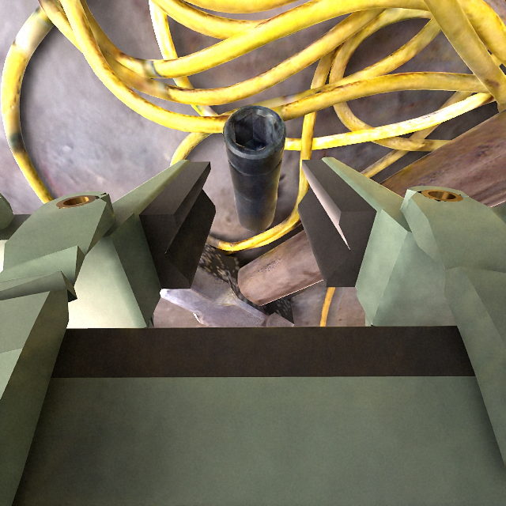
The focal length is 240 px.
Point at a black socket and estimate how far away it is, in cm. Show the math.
Location: (266, 136)
Edges: (229, 168), (281, 168)
Span in the image = 281 - 229 = 52 px
Actual span: about 2.1 cm
Distance from the camera = focal length * actual span / span in the image = 240 * 2.1 / 52 = 9.7 cm
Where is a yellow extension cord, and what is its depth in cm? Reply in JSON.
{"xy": [481, 20], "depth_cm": 8.1}
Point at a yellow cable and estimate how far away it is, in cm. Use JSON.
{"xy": [332, 290], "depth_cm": 21.4}
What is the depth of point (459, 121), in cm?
13.2
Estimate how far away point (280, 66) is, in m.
0.094
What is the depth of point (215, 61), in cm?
9.0
